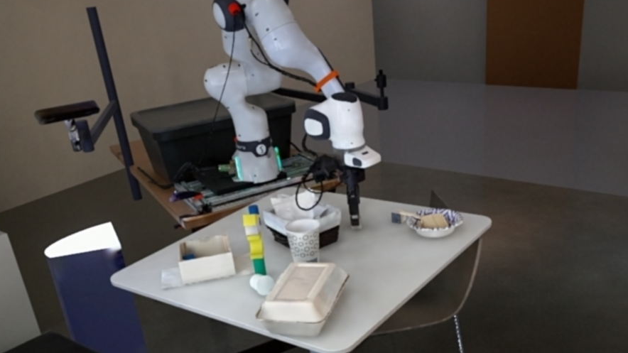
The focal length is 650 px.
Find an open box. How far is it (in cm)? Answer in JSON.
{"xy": [202, 268], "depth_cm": 160.9}
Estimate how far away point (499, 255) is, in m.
3.23
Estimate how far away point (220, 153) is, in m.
2.40
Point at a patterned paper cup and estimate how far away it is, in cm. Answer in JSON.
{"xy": [296, 230], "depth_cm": 163.1}
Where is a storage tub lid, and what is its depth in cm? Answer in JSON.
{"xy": [180, 114], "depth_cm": 246.3}
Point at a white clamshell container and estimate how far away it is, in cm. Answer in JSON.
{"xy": [314, 297], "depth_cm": 132.9}
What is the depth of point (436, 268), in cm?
156.4
